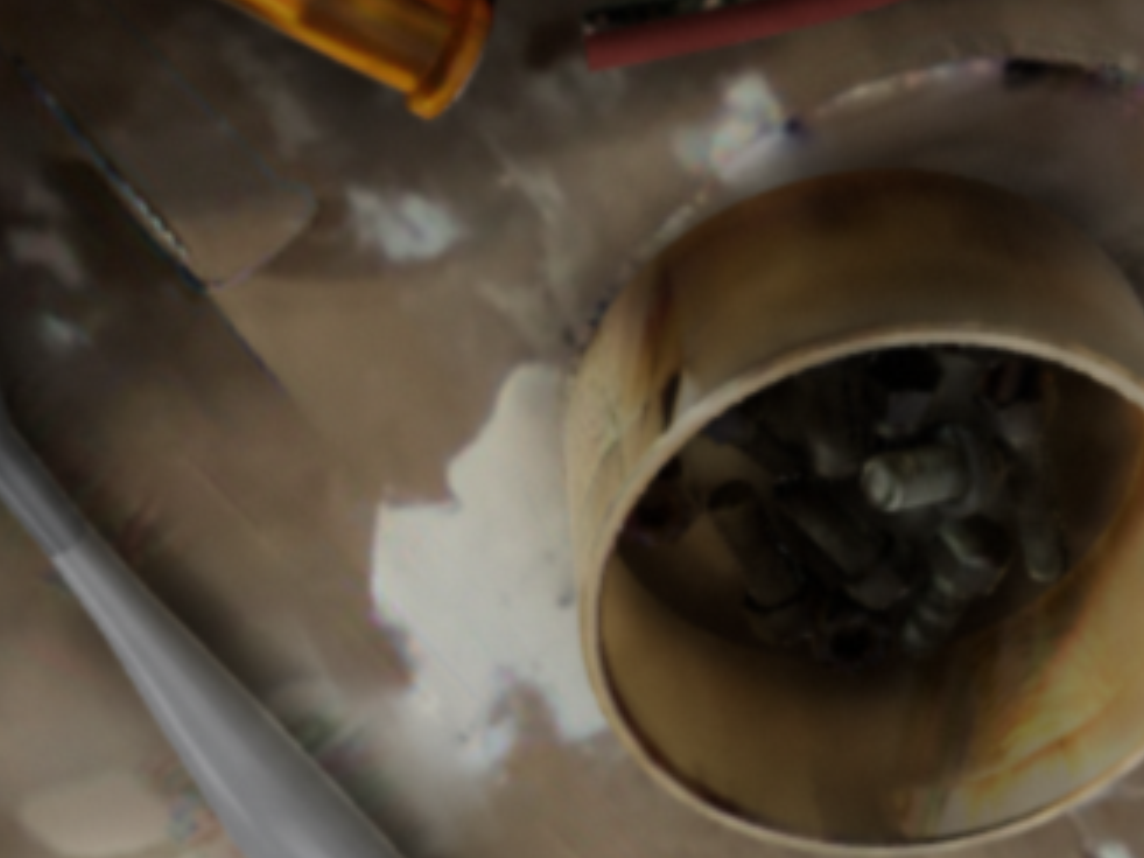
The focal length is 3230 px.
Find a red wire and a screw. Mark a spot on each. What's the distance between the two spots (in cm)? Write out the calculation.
Red wire: pixel (729, 22), depth ~ 29.4 cm
Screw: pixel (872, 565), depth ~ 31.9 cm
Gap across the image ~ 5.4 cm
Depth gap = 31.9 - 29.4 = 2.5 cm
Distance = sqrt(gap across the image**2 + depth gap**2) = sqrt(5.4**2 + 2.5**2) = 6.0 cm
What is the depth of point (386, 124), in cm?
30.4
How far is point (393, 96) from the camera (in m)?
0.303
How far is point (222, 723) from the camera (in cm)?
33.0
